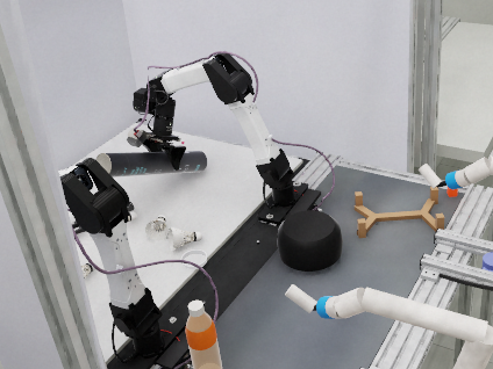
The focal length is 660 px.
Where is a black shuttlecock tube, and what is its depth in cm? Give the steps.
Position in the image: (163, 165)
Edges: (150, 152), (151, 174)
Size in pixels = sqrt((151 - 150)^2 + (174 - 152)^2) = 22 px
True size ≈ 6.7 cm
Distance = focal length * true size / size in pixels = 660 * 6.7 / 22 = 201.0 cm
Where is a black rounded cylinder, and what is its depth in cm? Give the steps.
Position in the image: (297, 240)
Edges: (277, 240), (342, 240)
Size in pixels = 342 - 277 = 65 px
True size ≈ 16.6 cm
Distance = focal length * true size / size in pixels = 660 * 16.6 / 65 = 168.6 cm
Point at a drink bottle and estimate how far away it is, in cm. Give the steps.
Position in the image: (205, 326)
Edges: (188, 344), (217, 338)
Size in pixels = sqrt((217 - 188)^2 + (344 - 338)^2) = 30 px
True size ≈ 5.9 cm
Distance = focal length * true size / size in pixels = 660 * 5.9 / 30 = 129.8 cm
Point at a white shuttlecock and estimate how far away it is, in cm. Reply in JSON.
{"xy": [156, 236], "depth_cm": 183.6}
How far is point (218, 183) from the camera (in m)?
2.048
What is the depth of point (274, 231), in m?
1.809
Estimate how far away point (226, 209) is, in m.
1.926
